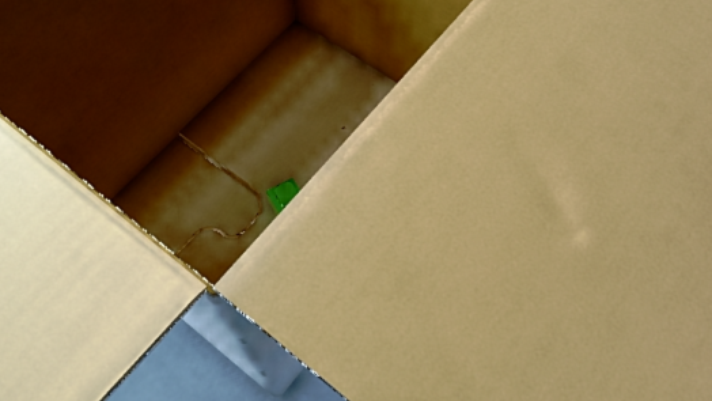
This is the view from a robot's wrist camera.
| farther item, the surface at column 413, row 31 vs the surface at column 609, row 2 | the surface at column 413, row 31 |
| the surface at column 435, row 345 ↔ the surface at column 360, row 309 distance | 1.8 cm |
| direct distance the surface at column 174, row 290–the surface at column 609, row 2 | 14.2 cm |
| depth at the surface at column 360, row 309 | 13.7 cm |
